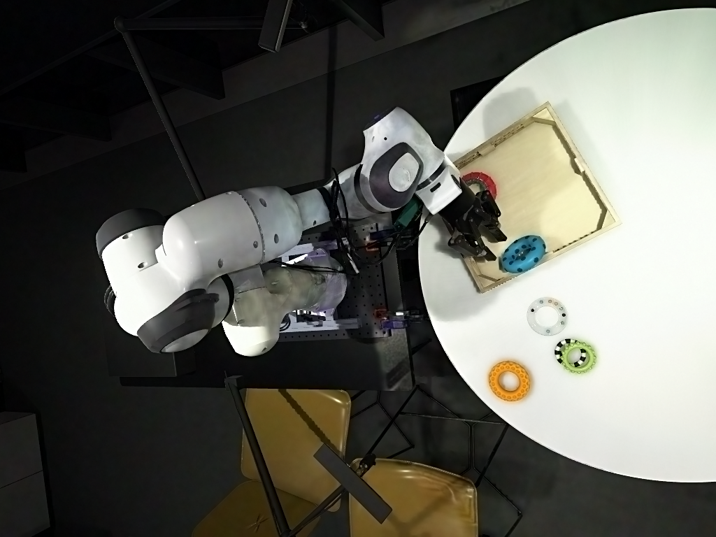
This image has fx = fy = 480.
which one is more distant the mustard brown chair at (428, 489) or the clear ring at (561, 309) mustard brown chair
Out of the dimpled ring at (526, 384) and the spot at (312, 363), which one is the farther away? spot at (312, 363)
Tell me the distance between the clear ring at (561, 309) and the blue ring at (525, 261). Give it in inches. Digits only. 5.3
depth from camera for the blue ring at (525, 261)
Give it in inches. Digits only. 37.8
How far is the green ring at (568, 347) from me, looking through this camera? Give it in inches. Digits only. 38.9
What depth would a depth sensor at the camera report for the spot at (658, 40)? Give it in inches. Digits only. 36.1
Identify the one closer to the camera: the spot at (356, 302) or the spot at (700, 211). spot at (700, 211)
